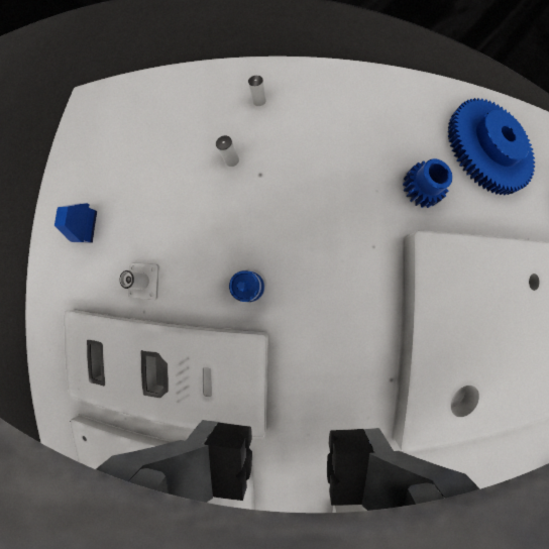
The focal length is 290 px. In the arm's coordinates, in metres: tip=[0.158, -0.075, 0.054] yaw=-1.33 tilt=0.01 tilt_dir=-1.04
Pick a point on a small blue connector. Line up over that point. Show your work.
Small blue connector: at (242, 285)
Spot straight below the gripper: (292, 392)
Error right in the image ≈ -0.022 m
Error up in the image ≈ 0.051 m
Image right, in the arm's axes = (cos(yaw), sin(yaw)) = (cos(-1.33), sin(-1.33)) = (0.238, -0.971)
Image up, in the arm's axes = (-sin(yaw), cos(yaw)) = (0.971, 0.238)
Move = error right × image right + error up × image up = -0.022 × (0.238, -0.971) + 0.051 × (0.971, 0.238) = (0.044, 0.034) m
New position = tip + move = (0.158, -0.075) + (0.044, 0.034) = (0.202, -0.041) m
Distance to move = √(0.044² + 0.034²) = 0.056 m
Already lined up (within 0.02 m)? 0.056 ≥ 0.02, so no
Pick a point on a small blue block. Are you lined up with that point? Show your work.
Small blue block: at (76, 225)
Spot straight below the gripper: (292, 392)
Error right in the image ≈ -0.116 m
Error up in the image ≈ 0.074 m
Image right, in the arm's axes = (cos(yaw), sin(yaw)) = (cos(-1.33), sin(-1.33)) = (0.238, -0.971)
Image up, in the arm's axes = (-sin(yaw), cos(yaw)) = (0.971, 0.238)
Move = error right × image right + error up × image up = -0.116 × (0.238, -0.971) + 0.074 × (0.971, 0.238) = (0.044, 0.130) m
New position = tip + move = (0.158, -0.075) + (0.044, 0.130) = (0.202, 0.055) m
Distance to move = √(0.044² + 0.130²) = 0.137 m
Lined up (within 0.02 m)? 0.137 ≥ 0.02, so no
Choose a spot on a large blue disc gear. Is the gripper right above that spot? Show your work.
Large blue disc gear: at (484, 135)
Spot straight below the gripper: (292, 392)
Error right in the image ≈ 0.098 m
Error up in the image ≈ 0.135 m
Image right, in the arm's axes = (cos(yaw), sin(yaw)) = (cos(-1.33), sin(-1.33)) = (0.238, -0.971)
Image up, in the arm's axes = (-sin(yaw), cos(yaw)) = (0.971, 0.238)
Move = error right × image right + error up × image up = 0.098 × (0.238, -0.971) + 0.135 × (0.971, 0.238) = (0.154, -0.063) m
New position = tip + move = (0.158, -0.075) + (0.154, -0.063) = (0.312, -0.138) m
Distance to move = √(0.154² + (-0.063)²) = 0.166 m
Lined up (within 0.02 m)? 0.166 ≥ 0.02, so no
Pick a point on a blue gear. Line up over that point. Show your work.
Blue gear: at (417, 180)
Spot straight below the gripper: (292, 392)
Error right in the image ≈ 0.054 m
Error up in the image ≈ 0.104 m
Image right, in the arm's axes = (cos(yaw), sin(yaw)) = (cos(-1.33), sin(-1.33)) = (0.238, -0.971)
Image up, in the arm's axes = (-sin(yaw), cos(yaw)) = (0.971, 0.238)
Move = error right × image right + error up × image up = 0.054 × (0.238, -0.971) + 0.104 × (0.971, 0.238) = (0.114, -0.028) m
New position = tip + move = (0.158, -0.075) + (0.114, -0.028) = (0.272, -0.103) m
Distance to move = √(0.114² + (-0.028)²) = 0.117 m
Already lined up (within 0.02 m)? 0.117 ≥ 0.02, so no
